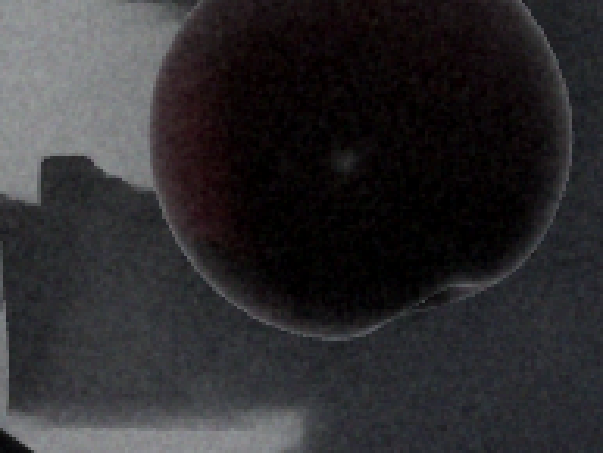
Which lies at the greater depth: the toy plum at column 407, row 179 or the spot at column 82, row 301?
the spot at column 82, row 301

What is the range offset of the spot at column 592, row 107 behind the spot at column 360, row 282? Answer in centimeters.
4.7 cm

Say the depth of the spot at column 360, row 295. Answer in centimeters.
15.9 cm

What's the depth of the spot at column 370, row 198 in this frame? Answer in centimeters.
15.2 cm

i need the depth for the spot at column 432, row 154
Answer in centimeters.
15.2 cm

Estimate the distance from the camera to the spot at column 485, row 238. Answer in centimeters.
15.9 cm

